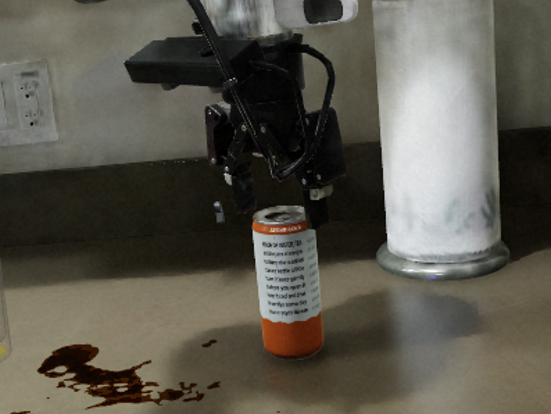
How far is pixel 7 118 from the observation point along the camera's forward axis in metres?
1.229

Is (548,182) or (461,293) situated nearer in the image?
(461,293)

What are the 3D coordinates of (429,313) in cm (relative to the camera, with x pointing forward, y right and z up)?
(92.5, 15.3, -10.6)

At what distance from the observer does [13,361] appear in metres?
0.887

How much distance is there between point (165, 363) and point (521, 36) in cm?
66.2

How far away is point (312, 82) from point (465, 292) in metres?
0.389

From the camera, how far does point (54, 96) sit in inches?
48.28

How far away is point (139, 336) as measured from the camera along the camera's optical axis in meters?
0.923

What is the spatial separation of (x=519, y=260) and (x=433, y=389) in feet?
1.069

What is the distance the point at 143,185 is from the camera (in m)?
1.240

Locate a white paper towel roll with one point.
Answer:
(453, 71)

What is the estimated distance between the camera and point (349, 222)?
4.068ft

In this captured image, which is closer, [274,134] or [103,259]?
[274,134]

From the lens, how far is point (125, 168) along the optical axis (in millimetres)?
1233

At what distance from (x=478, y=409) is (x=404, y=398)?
0.059 m

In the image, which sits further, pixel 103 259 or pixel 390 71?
pixel 103 259

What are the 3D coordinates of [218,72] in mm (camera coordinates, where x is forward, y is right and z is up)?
(667, -42, 99)

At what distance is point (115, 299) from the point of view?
103.1cm

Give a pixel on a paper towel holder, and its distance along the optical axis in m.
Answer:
(444, 271), 1.004 m
